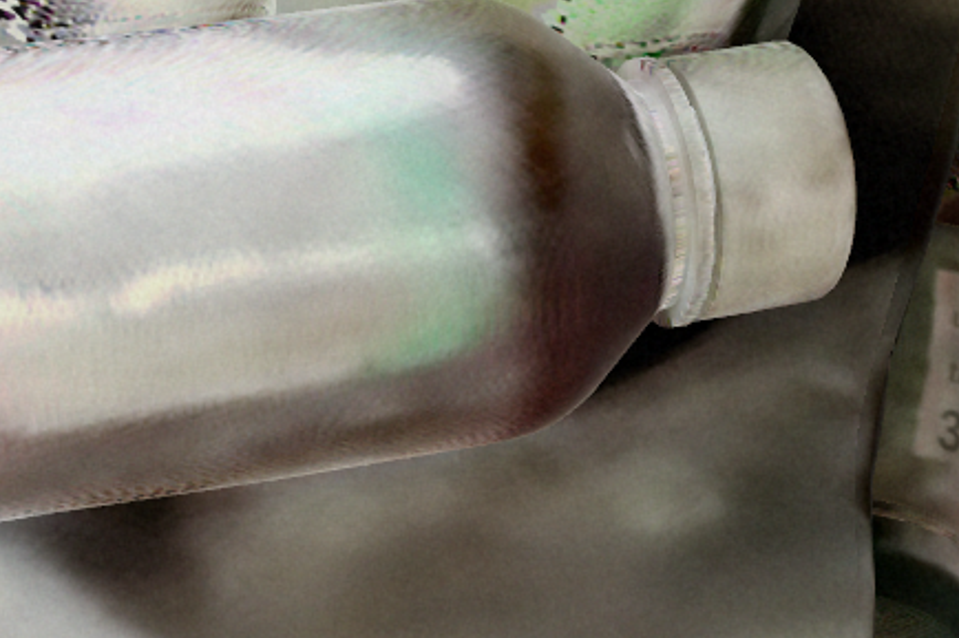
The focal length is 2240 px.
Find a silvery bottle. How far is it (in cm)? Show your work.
Pixel: (20, 206)
Edge pixels: (252, 17), (321, 472)
Size in pixels = √((321 - 252)² + (472 - 17)²) = 460 px
Real size ≈ 5.0 cm
Depth = focal length · real size / size in pixels = 2240 · 5.0 / 460 = 24.3 cm
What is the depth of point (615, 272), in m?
0.238
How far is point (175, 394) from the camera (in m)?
0.229
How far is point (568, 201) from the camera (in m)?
0.233
